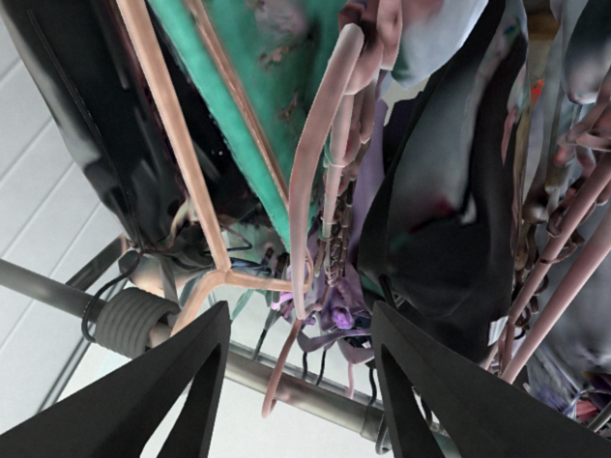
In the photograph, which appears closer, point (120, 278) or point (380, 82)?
point (380, 82)

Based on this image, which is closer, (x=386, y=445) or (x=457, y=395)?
(x=457, y=395)

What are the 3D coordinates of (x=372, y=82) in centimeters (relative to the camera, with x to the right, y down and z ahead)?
(2.9, -6.3, 13.9)

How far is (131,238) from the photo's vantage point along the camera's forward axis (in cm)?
28.9

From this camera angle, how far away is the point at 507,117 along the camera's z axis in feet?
0.72

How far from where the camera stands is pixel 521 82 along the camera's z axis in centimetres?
23.0

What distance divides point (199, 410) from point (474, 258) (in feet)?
0.46

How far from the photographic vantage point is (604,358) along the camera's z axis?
187 millimetres

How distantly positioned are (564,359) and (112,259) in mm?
390

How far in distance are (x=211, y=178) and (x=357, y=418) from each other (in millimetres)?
285

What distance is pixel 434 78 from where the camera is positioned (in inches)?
12.74

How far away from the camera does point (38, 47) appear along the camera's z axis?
186 mm

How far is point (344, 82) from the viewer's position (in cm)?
8.1

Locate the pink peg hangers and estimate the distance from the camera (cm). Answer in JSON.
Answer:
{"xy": [574, 88], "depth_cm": 17.2}

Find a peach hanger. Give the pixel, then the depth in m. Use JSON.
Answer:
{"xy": [167, 109], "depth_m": 0.180}

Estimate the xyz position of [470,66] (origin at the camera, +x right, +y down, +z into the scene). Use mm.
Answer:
(103, -102, 204)

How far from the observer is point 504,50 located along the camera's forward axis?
0.20 meters

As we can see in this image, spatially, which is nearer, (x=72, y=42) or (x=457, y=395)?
(x=457, y=395)

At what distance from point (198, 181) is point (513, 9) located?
240 millimetres
